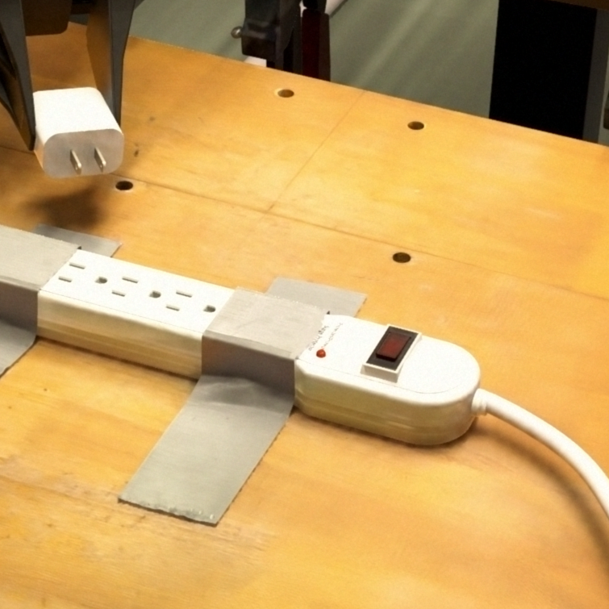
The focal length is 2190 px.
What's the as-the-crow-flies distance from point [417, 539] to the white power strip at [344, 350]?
Approximately 10.6 centimeters.
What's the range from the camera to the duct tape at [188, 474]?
Approximately 97.5 centimeters.
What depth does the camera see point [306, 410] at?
Approximately 101.0 centimeters.
